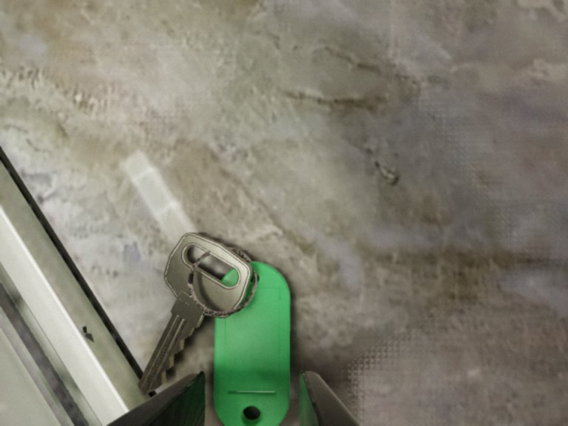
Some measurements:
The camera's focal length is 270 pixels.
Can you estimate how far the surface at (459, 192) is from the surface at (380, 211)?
2.5 cm.
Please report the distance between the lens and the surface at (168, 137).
8.5 cm.
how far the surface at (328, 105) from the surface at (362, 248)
4.6 cm.
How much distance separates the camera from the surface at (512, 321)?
8.3 cm.
